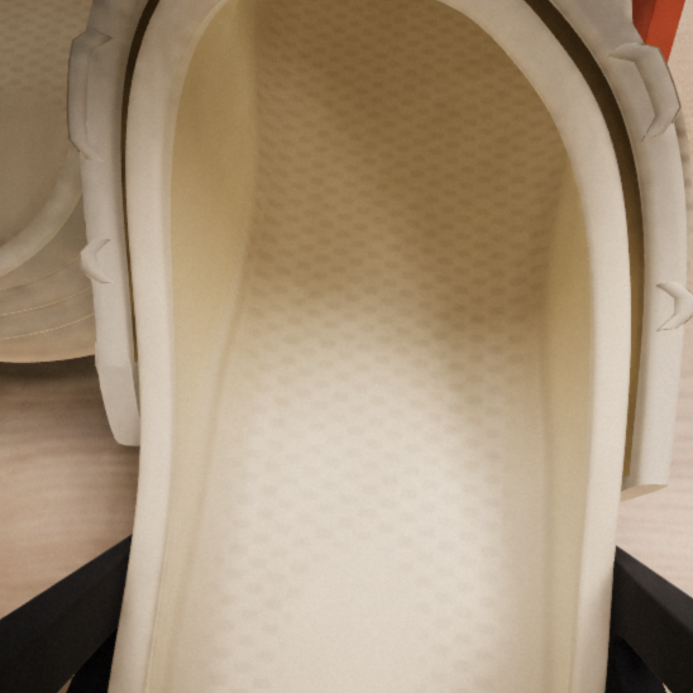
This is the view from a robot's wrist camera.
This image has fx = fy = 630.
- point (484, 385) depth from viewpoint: 5 inches
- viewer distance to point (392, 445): 5 inches
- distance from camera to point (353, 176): 6 inches
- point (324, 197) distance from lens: 6 inches
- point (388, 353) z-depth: 5 inches
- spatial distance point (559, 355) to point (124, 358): 3 inches
